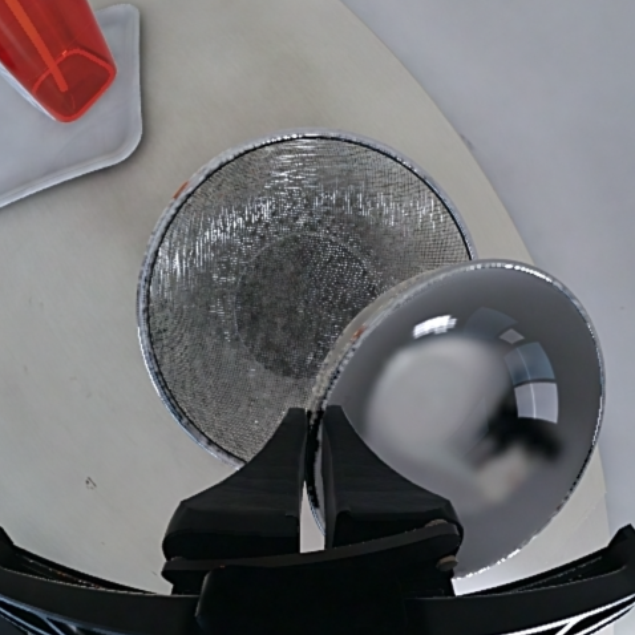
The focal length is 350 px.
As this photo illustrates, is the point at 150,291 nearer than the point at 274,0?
Yes

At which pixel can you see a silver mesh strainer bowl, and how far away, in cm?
(156, 276), 18.0 cm

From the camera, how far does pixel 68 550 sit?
23.3 centimetres

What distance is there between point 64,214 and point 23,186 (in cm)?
5.3

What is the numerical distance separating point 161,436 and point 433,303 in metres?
0.231

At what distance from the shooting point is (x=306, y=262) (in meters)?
0.258

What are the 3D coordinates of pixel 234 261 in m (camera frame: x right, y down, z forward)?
(-0.060, -0.041, 0.247)

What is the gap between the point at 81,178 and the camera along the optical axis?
0.227 metres

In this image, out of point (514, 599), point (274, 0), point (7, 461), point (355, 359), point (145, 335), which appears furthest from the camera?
point (274, 0)

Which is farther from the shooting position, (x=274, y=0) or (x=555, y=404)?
(x=274, y=0)

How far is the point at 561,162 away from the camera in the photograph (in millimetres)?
218

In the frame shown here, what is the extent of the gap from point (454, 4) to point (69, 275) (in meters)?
0.379

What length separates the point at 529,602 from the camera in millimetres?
34

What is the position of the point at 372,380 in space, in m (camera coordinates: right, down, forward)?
(0.025, 0.028, 0.153)

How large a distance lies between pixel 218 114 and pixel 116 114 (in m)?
0.090

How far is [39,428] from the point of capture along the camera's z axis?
22.7 cm

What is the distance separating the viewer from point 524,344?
147 mm

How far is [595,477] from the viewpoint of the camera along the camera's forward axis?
38.2 cm
